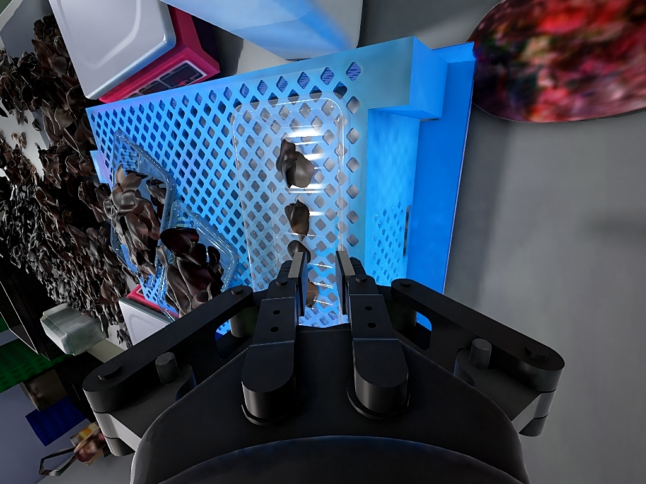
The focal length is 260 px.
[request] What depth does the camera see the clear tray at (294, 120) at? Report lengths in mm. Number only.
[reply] 241
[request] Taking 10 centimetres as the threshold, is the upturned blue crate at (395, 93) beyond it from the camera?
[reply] yep
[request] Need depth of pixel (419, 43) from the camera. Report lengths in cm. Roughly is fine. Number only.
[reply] 20
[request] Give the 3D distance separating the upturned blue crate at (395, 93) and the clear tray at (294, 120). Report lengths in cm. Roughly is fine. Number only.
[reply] 9
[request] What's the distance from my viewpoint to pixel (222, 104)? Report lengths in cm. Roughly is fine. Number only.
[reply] 49
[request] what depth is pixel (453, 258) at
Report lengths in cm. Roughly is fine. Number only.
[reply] 38
